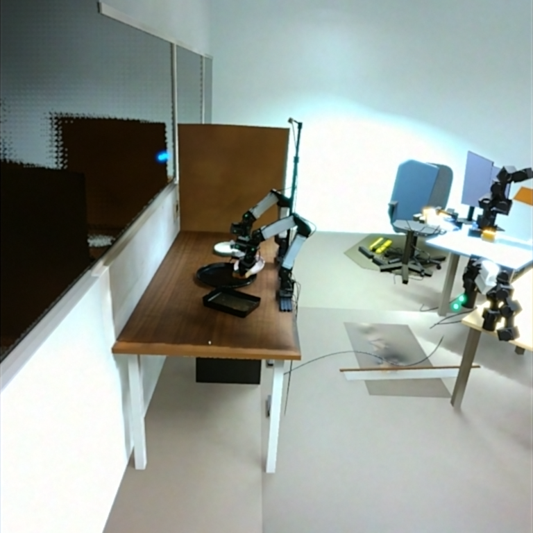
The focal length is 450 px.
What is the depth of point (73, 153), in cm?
151.4
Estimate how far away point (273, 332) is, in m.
2.112
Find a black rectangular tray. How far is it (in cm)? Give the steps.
Pixel: (240, 307)
Edges: (206, 294), (255, 309)
Apparent span = sqrt((255 - 206)**2 + (309 - 294)**2) = 51 px
Actual span ~ 27.8 cm
Distance = focal length * actual span / apparent span = 450 * 27.8 / 51 = 245.3 cm
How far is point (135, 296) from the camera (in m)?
2.263
